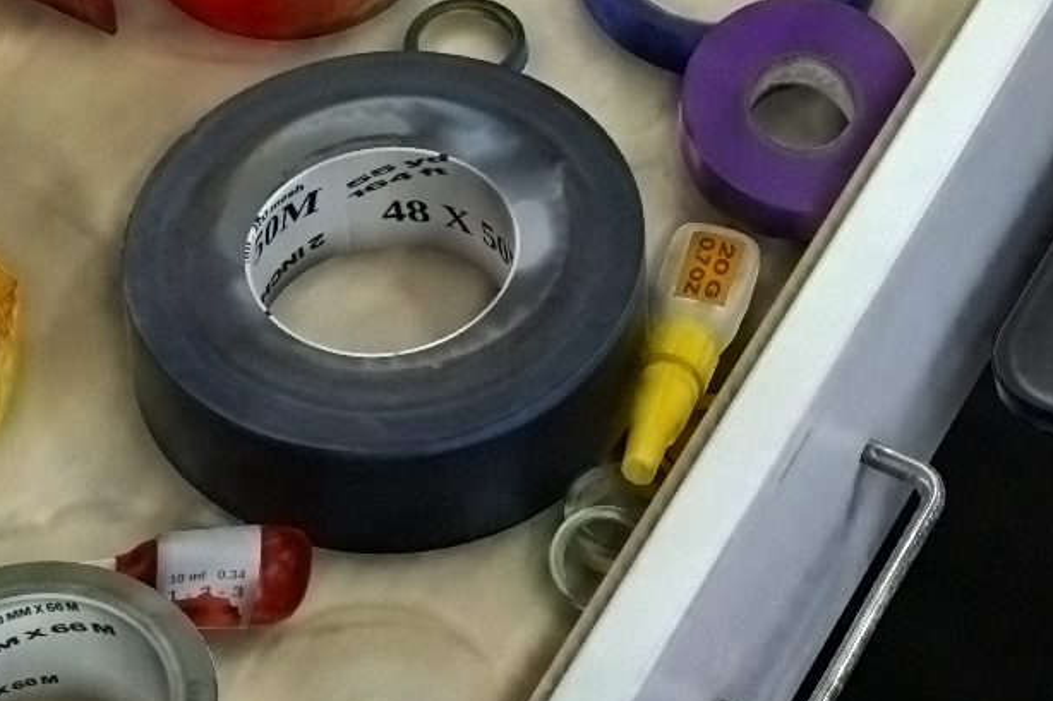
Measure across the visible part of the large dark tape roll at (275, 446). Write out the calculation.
True span: about 15.0 cm
Edges: (123, 302), (647, 302)
Span in pixels = 647 - 123 = 524 px
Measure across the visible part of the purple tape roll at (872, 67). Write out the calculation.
True span: about 7.4 cm
Edges: (714, 208), (842, 3)
Span in pixels = sqrt((842 - 714)^2 + (208 - 3)^2) = 242 px
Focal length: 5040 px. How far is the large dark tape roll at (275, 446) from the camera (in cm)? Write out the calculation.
Depth = focal length * true span / span in pixels = 5040 * 15.0 / 524 = 144.3 cm
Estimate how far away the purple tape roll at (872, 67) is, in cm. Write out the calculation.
Depth = focal length * true span / span in pixels = 5040 * 7.4 / 242 = 154.1 cm
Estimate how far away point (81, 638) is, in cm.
138.7
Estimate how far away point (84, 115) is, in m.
1.550
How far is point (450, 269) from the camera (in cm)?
150.5
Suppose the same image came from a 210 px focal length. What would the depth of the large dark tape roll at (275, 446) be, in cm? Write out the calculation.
Depth = focal length * true span / span in pixels = 210 * 15.0 / 524 = 6.0 cm
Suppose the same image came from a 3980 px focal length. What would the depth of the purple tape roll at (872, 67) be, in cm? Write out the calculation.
Depth = focal length * true span / span in pixels = 3980 * 7.4 / 242 = 121.7 cm
